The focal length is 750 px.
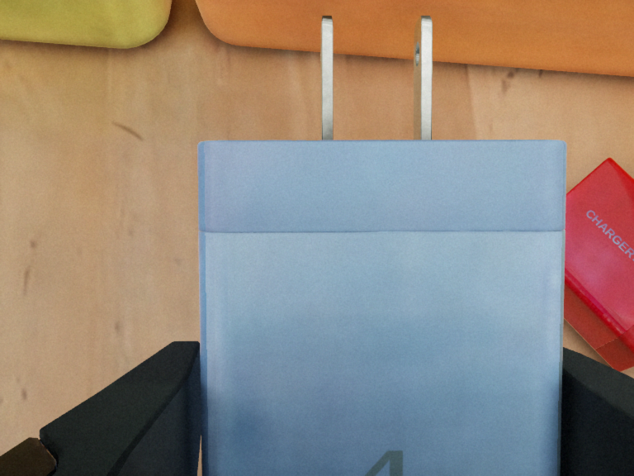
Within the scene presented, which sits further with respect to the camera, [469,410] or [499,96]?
[499,96]

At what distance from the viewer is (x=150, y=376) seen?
90 millimetres

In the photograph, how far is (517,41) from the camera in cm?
27.3

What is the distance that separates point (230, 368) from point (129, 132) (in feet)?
0.69

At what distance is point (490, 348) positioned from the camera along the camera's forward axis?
8.8 centimetres

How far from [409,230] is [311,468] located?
30mm

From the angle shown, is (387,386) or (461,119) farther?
(461,119)

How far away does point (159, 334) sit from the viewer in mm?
257

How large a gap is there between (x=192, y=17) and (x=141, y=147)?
6.0 cm

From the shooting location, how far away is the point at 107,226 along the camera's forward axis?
269 mm

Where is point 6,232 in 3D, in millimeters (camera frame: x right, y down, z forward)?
(-111, -2, 268)

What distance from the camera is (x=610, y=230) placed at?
24.3cm

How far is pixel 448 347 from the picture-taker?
3.46 inches

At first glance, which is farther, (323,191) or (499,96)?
(499,96)

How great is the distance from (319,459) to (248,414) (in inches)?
0.40

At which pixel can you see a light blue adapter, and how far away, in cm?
[372,340], 8.8 cm

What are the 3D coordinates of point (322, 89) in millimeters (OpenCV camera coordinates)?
(1, -19, 96)

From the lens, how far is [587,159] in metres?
0.28
